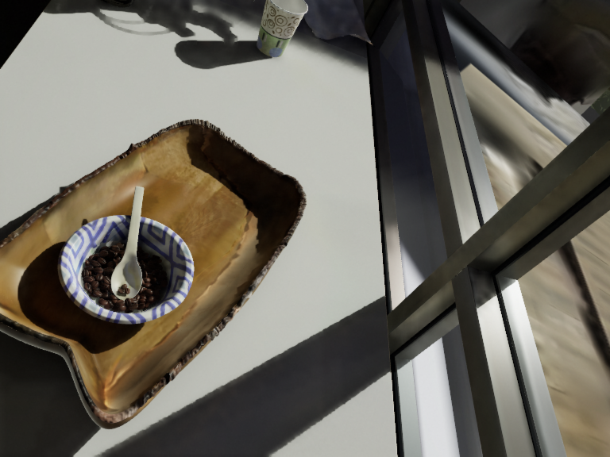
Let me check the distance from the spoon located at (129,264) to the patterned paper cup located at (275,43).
~61.9 cm
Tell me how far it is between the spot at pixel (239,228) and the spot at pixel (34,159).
~29.8 cm
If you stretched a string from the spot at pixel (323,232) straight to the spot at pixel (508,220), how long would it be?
~28.4 cm
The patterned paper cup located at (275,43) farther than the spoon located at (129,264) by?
~42.1 cm
